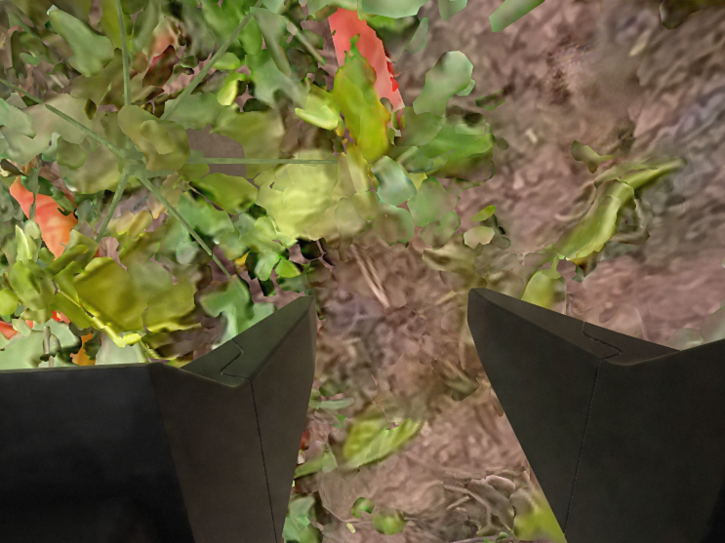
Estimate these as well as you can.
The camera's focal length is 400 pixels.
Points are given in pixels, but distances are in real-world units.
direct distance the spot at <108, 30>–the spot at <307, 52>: 9.7cm.
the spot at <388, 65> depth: 15.5cm.
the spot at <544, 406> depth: 7.5cm.
